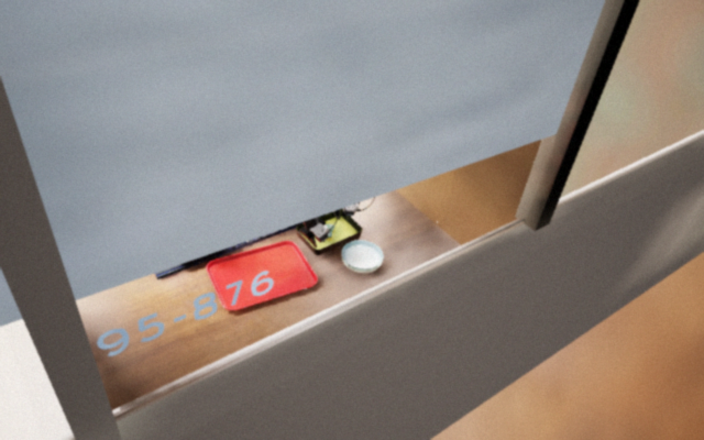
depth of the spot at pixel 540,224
2.18 meters
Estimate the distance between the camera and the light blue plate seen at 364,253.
2.50 meters
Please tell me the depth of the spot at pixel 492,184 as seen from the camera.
2.35 meters
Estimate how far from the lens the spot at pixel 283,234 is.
2.58 meters
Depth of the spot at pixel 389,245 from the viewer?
2.58 meters
